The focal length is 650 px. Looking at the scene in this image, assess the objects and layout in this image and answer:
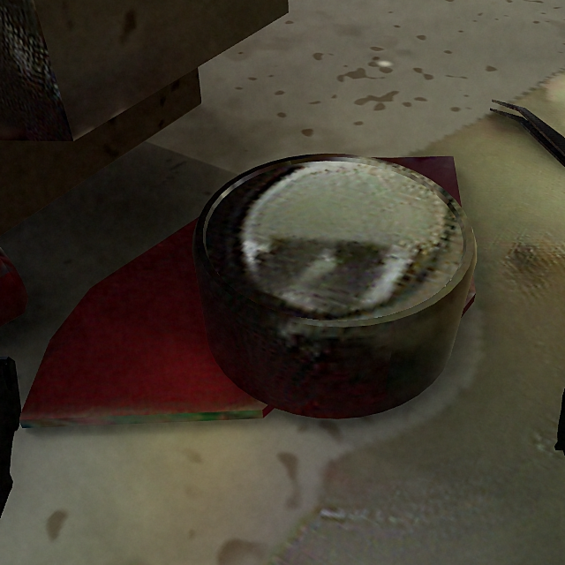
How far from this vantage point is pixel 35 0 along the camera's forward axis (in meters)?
0.120

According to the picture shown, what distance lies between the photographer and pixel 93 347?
150 mm

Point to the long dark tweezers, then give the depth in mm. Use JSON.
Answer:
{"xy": [545, 134], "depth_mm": 212}

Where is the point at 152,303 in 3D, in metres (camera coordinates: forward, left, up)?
(0.160, 0.032, -0.005)

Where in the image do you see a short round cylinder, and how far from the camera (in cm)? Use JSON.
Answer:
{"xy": [356, 301], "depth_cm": 12.3}

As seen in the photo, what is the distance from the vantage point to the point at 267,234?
5.42 inches

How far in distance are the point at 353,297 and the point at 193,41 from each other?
0.264 ft

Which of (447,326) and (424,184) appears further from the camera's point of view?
(424,184)

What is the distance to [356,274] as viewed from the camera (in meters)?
0.128

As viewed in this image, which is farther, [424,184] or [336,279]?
[424,184]

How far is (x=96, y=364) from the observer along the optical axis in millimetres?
146

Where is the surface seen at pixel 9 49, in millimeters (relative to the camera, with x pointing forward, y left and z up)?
(133, 55, 47)

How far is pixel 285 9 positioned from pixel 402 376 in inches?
4.59

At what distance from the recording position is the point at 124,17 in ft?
0.456

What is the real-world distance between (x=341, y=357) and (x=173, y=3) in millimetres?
90

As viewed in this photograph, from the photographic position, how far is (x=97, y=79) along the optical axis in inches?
5.46

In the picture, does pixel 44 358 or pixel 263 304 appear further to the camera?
pixel 44 358

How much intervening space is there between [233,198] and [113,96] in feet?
0.113

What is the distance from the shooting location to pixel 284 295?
12.4 centimetres
